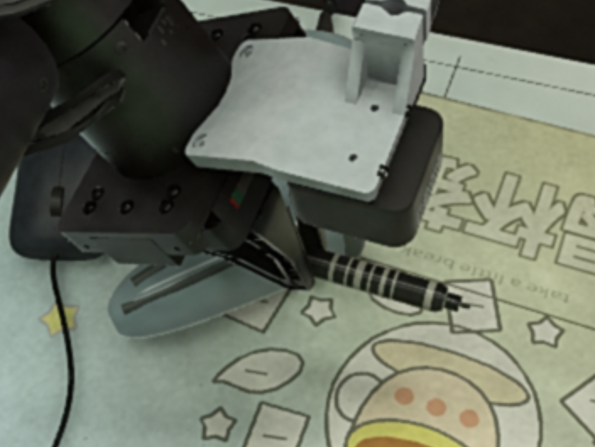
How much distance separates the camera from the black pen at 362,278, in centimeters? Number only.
40.6
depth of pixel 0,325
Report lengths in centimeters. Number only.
51.2
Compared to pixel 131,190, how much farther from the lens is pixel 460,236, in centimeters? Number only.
18.6
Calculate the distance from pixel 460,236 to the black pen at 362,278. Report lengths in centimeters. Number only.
13.9
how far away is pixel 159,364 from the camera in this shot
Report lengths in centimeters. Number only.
49.4
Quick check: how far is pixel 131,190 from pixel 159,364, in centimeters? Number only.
17.1
